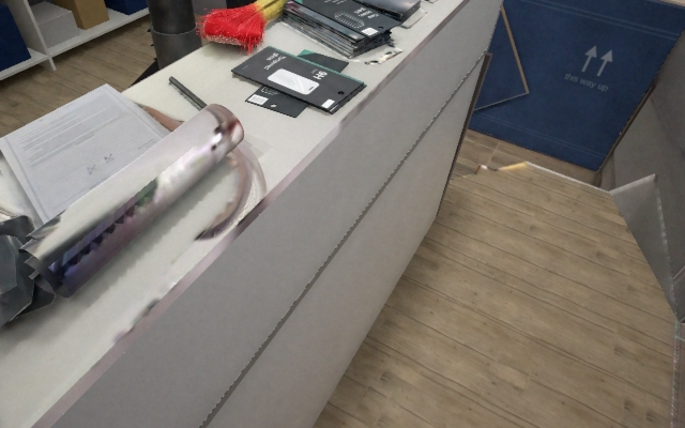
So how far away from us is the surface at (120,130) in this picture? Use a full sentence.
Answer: Looking through the camera, the surface at (120,130) is about 0.6 m away.
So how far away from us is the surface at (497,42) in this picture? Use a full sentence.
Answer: Looking through the camera, the surface at (497,42) is about 2.3 m away.
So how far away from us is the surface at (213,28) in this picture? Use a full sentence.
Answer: Looking through the camera, the surface at (213,28) is about 0.8 m away.
